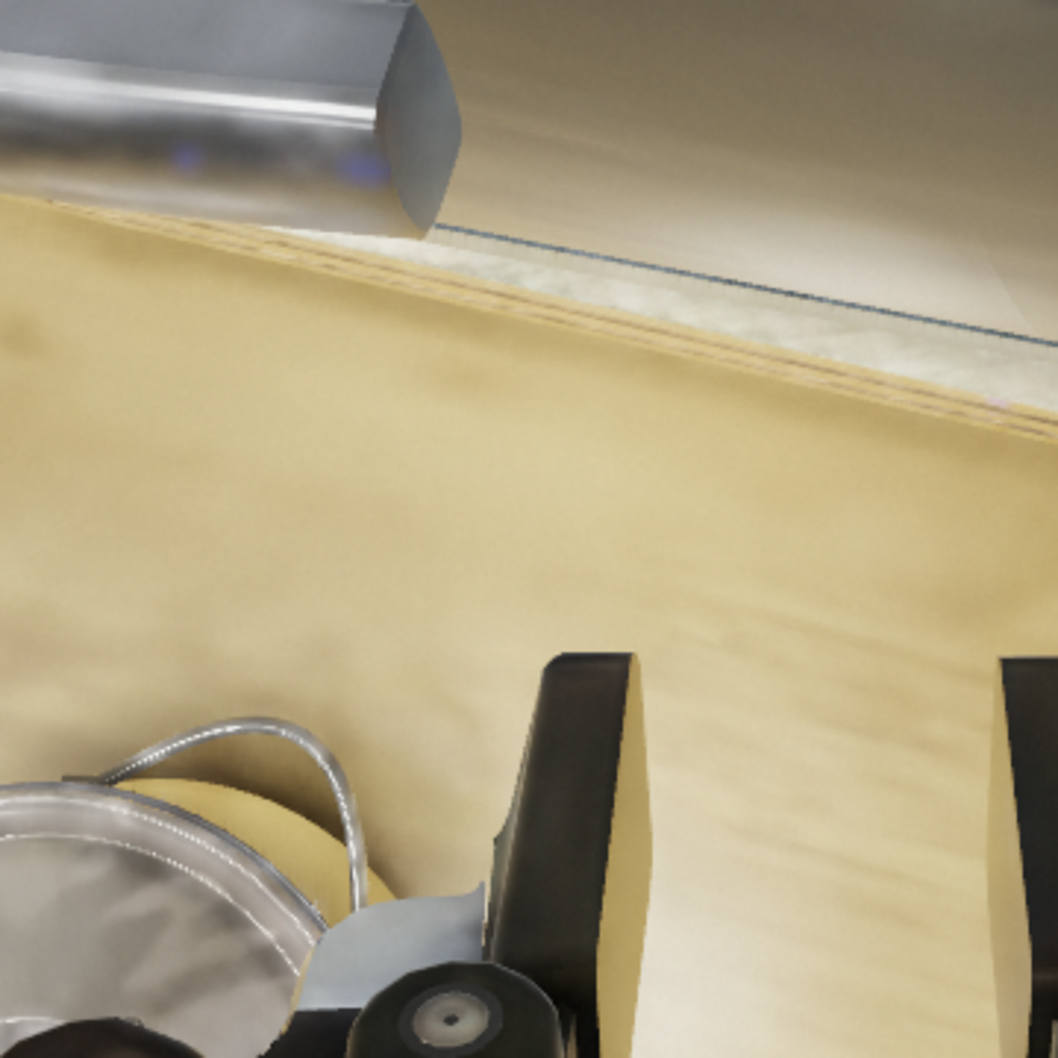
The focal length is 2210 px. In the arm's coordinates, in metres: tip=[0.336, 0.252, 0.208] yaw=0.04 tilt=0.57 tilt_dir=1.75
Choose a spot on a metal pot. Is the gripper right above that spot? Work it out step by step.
Metal pot: pixel (280, 847)
Where the gripper would land: (943, 671)
Gap right in the picture: about -0.115 m
Gap up in the picture: about -0.030 m
Picture right, in the arm's axes = (cos(yaw), sin(yaw)) = (cos(0.04), sin(0.04)) = (0.999, 0.040)
Picture up, in the arm's axes = (-sin(yaw), cos(yaw)) = (-0.040, 0.999)
Move = gap right * picture right + gap up * picture up = -0.115 * (0.999, 0.040) + (-0.030) * (-0.040, 0.999) = (-0.114, -0.035) m
New position = tip + move = (0.336, 0.252) + (-0.114, -0.035) = (0.222, 0.217) m
Length of the move = sqrt((-0.114)^2 + (-0.035)^2) = 0.119 m
Lined up (within 0.02 m)? 0.119 >= 0.02, so no
